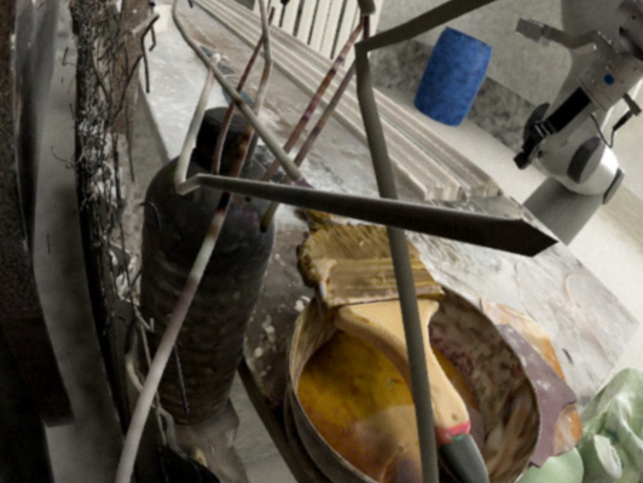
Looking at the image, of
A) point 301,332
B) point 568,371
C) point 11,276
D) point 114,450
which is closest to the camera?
point 301,332

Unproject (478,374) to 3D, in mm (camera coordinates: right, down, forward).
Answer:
(119, 102, 282)

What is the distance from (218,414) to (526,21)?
577mm

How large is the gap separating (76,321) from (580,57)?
4.402 ft

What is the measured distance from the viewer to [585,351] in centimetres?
38.8

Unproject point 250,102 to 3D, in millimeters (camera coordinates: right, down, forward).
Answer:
(-111, -220, 609)

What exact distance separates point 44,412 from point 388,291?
850 millimetres

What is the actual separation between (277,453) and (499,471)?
2.734 feet

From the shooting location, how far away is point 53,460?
67.9cm

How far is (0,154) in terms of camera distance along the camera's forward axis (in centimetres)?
35.6

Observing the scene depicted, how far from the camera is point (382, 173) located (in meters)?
0.03

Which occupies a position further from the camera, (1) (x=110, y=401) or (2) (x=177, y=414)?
(1) (x=110, y=401)

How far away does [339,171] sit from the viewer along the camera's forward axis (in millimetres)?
522

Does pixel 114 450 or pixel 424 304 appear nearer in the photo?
pixel 424 304

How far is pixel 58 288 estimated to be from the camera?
1.03 metres

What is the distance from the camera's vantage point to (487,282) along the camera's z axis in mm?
432

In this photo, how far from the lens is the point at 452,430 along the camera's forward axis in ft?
0.58
